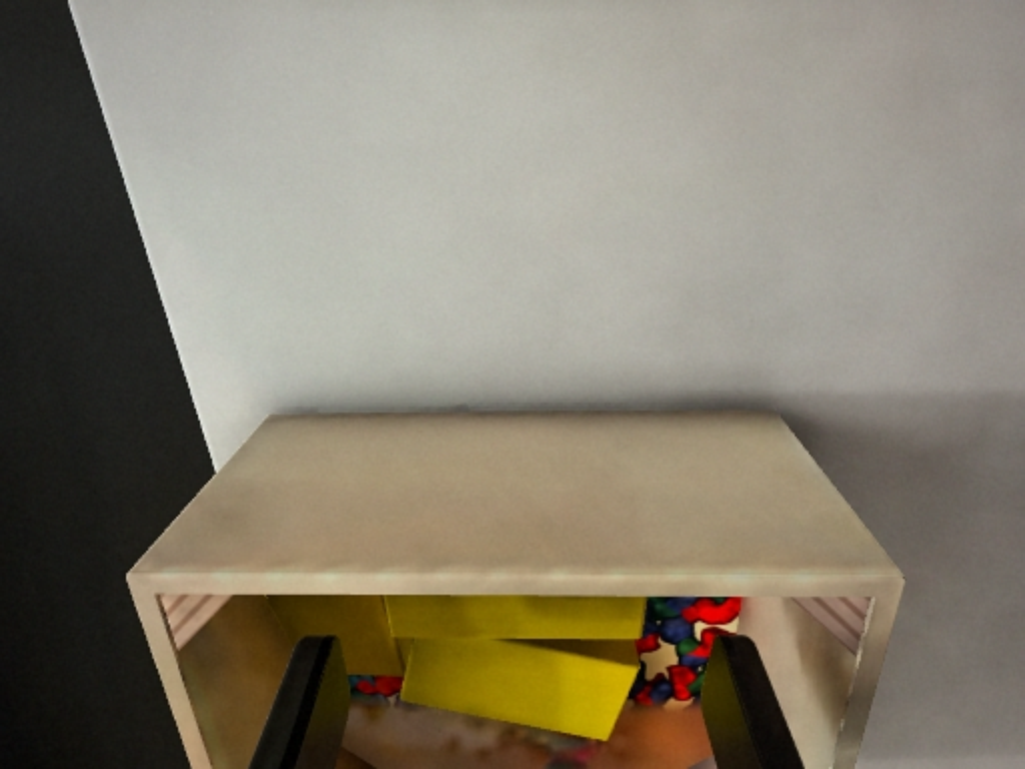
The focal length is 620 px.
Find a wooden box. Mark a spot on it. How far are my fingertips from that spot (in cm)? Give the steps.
Where the fingertips would meet: at (523, 631), depth ≈ 12.7 cm
Wooden box: at (727, 467), depth ≈ 13.4 cm
Forward = object depth − fingertip depth = 13.4 − 12.7 = 0.7 cm
Right of the fingertips ≈ 4.4 cm
Down from the fingertips ≈ -3.3 cm
Total distance = √(forward² + right² + down²) = √(0.7² + 4.4² + (-3.3)²) = 5.5 cm
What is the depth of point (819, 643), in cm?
12.5
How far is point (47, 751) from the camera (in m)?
0.618
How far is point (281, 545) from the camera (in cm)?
11.3
